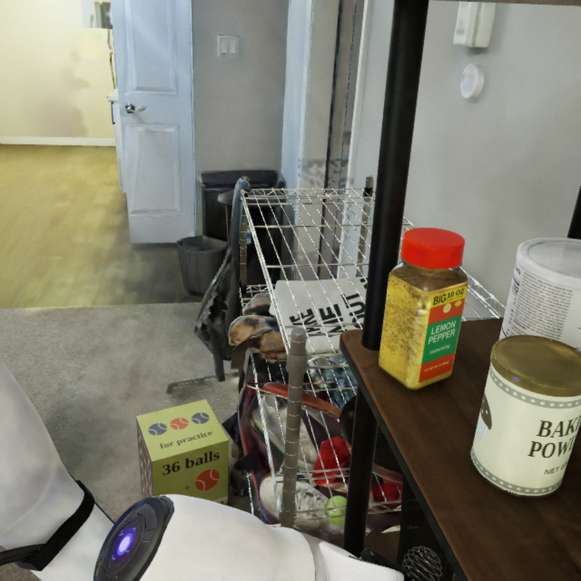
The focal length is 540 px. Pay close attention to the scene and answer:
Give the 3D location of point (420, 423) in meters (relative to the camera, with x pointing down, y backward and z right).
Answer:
(0.118, -0.479, 0.116)

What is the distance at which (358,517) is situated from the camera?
27.47 inches

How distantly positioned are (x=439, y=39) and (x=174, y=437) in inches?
48.72

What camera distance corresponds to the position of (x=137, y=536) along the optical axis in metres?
0.35

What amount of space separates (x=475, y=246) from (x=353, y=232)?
0.80 m

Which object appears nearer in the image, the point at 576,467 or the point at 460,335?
the point at 576,467

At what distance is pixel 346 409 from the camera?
106.6 cm

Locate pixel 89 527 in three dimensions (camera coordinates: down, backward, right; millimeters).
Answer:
(181, -411, -153)

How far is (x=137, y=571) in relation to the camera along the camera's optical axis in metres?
0.33

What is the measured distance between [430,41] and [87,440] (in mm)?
1707

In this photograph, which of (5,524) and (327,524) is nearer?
(5,524)

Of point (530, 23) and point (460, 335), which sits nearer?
point (460, 335)

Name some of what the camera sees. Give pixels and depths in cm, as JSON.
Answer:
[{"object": "spice jar", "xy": [423, 296], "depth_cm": 47.6}, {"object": "small can", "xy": [538, 438], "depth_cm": 38.0}]

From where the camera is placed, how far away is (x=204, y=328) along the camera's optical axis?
169.8 cm

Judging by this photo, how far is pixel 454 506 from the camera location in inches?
15.57

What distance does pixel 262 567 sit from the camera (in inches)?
14.26

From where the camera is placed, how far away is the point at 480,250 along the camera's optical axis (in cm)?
106.8

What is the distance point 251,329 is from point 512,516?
3.235 feet
